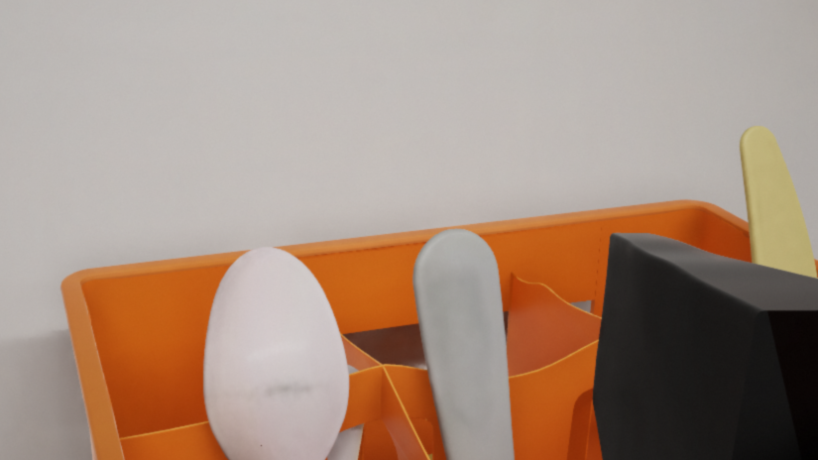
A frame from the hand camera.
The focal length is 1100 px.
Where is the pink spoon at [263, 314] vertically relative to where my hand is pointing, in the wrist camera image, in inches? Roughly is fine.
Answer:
2 down
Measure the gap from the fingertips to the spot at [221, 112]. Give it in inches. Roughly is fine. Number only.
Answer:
8
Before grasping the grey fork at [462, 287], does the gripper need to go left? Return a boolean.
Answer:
False
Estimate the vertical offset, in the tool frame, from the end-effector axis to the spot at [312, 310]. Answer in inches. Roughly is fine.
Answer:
2 down
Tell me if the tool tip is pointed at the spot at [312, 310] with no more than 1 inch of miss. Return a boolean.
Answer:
False
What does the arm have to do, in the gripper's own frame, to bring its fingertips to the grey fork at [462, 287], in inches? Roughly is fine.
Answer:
2 right, then 2 down, then 5 forward
